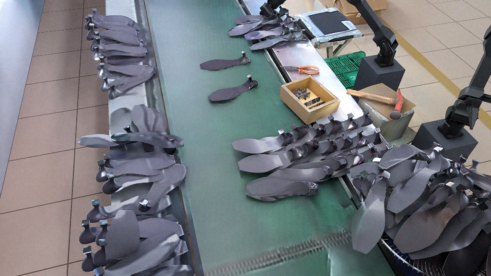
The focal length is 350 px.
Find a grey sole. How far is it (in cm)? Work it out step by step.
Pixel: (372, 214)
Edges: (359, 251), (386, 171)
Size in pixels = √((386 − 359)² + (251 − 171)²) = 84 px
Actual size ≈ 22.3 cm
Distance = focal length × actual size ÷ size in pixels = 350 × 22.3 ÷ 84 = 92.9 cm
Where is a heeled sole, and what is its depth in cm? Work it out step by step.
Pixel: (218, 65)
Edges: (203, 69), (247, 56)
Size in pixels = √((247 − 203)² + (69 − 56)²) = 46 px
Actual size ≈ 20.7 cm
Distance = focal length × actual size ÷ size in pixels = 350 × 20.7 ÷ 46 = 157.5 cm
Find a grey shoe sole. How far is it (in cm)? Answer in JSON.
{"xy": [244, 29], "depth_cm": 178.8}
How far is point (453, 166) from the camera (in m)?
1.04
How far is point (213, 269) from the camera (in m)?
0.97
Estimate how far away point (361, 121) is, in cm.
130.1
